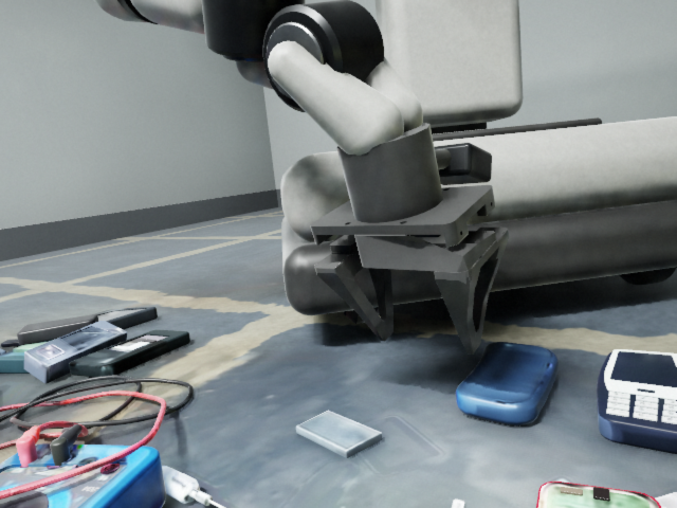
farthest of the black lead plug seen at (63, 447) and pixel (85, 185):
Pixel (85, 185)
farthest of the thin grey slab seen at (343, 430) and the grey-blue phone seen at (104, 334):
The grey-blue phone
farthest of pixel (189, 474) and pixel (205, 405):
Pixel (205, 405)
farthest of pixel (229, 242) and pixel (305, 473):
Pixel (229, 242)
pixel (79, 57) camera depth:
184 cm
